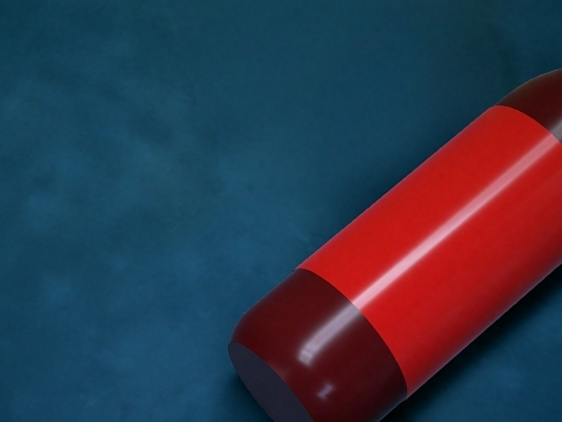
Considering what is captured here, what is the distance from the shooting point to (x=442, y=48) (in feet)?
2.085

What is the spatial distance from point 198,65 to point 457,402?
5.73 inches

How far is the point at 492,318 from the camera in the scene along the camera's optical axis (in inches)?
21.90

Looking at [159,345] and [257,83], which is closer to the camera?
[159,345]

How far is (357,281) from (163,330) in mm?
78

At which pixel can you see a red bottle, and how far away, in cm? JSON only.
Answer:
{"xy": [510, 221], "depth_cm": 54.8}

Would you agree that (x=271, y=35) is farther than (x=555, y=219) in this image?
Yes

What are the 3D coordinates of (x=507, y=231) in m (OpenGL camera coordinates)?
(0.064, -0.006, -0.548)

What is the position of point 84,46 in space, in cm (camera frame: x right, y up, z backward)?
(-6.5, 5.4, -64.3)

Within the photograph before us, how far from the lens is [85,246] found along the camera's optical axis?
0.604m

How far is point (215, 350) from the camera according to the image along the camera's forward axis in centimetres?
58.3

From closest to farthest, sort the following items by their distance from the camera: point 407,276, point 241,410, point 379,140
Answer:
point 407,276
point 241,410
point 379,140

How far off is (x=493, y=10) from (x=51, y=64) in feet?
0.481

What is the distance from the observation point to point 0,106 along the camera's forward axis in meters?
0.633

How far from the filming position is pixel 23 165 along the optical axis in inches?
24.44

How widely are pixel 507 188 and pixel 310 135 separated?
9.1 cm

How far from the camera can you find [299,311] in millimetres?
534

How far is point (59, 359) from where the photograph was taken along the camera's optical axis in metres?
0.585
